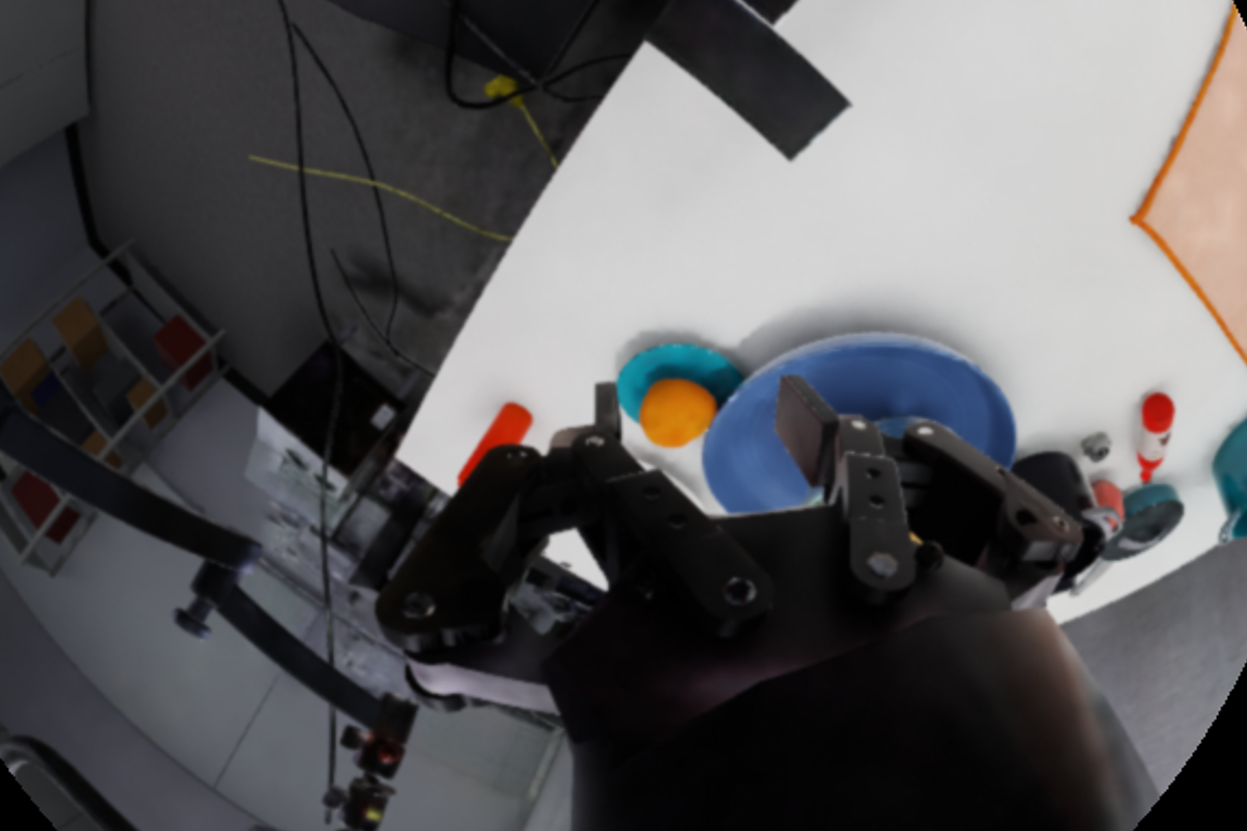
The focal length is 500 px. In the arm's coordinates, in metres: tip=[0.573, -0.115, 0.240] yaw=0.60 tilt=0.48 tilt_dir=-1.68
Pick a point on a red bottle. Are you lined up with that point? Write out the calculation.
Red bottle: at (1149, 422)
Where the gripper would land: (740, 209)
Offset right in the image ≈ 0.371 m
Offset up in the image ≈ -0.070 m
Image right, in the arm's axes = (cos(yaw), sin(yaw)) = (cos(0.60), sin(0.60)) = (0.825, 0.565)
Image up, in the arm's axes = (-sin(yaw), cos(yaw)) = (-0.565, 0.825)
Move = offset right · image right + offset up · image up = 0.371 · (0.825, 0.565) + (-0.070) · (-0.565, 0.825) = (0.346, 0.152) m
Target = tip + move = (0.573, -0.115) + (0.346, 0.152) = (0.919, 0.037) m
Distance to move = √(0.346² + 0.152²) = 0.378 m
Lined up (within 0.02 m)? 0.378 ≥ 0.02, so no
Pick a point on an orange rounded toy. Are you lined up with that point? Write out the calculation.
Orange rounded toy: at (668, 424)
Where the gripper would land: (740, 209)
Offset right in the image ≈ -0.024 m
Offset up in the image ≈ -0.143 m
Image right, in the arm's axes = (cos(yaw), sin(yaw)) = (cos(0.60), sin(0.60)) = (0.825, 0.565)
Image up, in the arm's axes = (-sin(yaw), cos(yaw)) = (-0.565, 0.825)
Move = offset right · image right + offset up · image up = -0.024 · (0.825, 0.565) + (-0.143) · (-0.565, 0.825) = (0.061, -0.132) m
Target = tip + move = (0.573, -0.115) + (0.061, -0.132) = (0.634, -0.247) m
Distance to move = √(0.061² + (-0.132)²) = 0.145 m
Lined up (within 0.02 m)? 0.145 ≥ 0.02, so no
